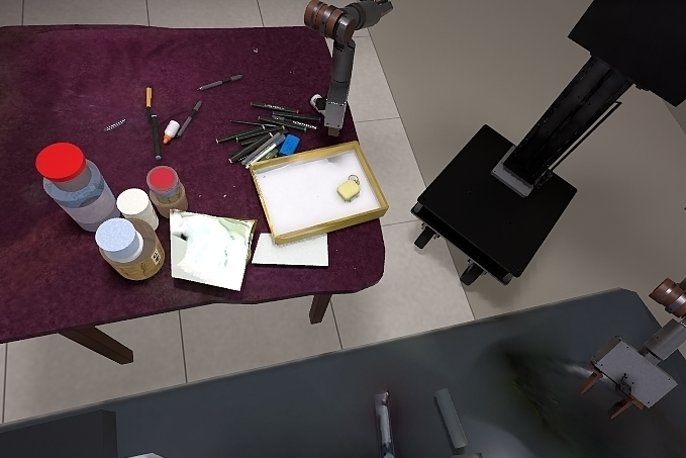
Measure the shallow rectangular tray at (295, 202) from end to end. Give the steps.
Actual size: about 31.1 cm
Edges: (261, 205), (373, 175)
Size in the image = sqrt((373 - 261)^2 + (205 - 175)^2) = 116 px
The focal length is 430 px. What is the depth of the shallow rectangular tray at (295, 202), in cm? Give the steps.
Distance from the camera = focal length * actual size / size in the image = 430 * 31.1 / 116 = 115.3 cm
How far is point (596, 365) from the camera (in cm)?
99.8
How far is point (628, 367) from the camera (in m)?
0.977
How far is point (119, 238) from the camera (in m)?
0.865
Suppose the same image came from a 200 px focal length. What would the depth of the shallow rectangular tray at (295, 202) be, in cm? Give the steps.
Distance from the camera = focal length * actual size / size in the image = 200 * 31.1 / 116 = 53.6 cm
